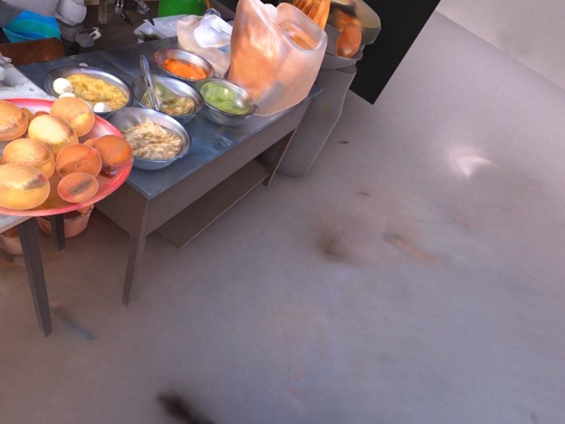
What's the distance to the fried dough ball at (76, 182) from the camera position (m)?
0.69 m
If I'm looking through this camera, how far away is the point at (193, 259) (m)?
1.70 m
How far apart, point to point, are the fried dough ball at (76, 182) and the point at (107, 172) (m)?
0.14 m
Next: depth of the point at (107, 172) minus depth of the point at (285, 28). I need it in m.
-0.57 m
